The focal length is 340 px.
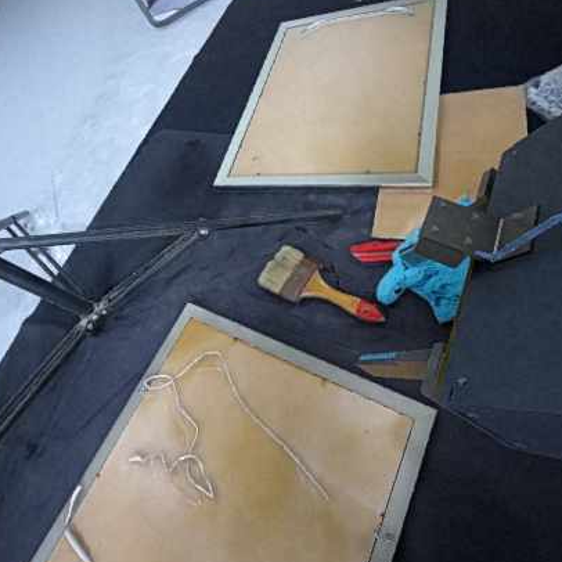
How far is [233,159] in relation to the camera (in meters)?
0.70

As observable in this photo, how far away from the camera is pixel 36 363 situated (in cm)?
62.7

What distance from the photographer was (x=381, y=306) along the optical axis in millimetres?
478

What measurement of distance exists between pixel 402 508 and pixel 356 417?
0.10 m

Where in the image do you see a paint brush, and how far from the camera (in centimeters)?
(276, 277), 52.9 centimeters

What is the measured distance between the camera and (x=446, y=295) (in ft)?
1.39

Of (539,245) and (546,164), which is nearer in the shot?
(539,245)

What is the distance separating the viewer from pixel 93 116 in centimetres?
99.1

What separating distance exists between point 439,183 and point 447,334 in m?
0.25

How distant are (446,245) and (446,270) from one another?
0.31m

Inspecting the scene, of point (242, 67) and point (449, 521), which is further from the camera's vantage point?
point (242, 67)

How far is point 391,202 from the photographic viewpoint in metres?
0.55

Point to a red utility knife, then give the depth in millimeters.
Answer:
(381, 251), 503 millimeters

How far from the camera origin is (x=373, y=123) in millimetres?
628

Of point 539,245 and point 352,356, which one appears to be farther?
point 352,356

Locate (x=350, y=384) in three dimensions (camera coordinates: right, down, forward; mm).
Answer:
(90, 131, 432)

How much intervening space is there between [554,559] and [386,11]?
1.00m

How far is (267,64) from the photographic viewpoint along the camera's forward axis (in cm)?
81.8

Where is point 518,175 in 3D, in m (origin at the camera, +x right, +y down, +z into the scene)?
(0.125, -0.056, 0.172)
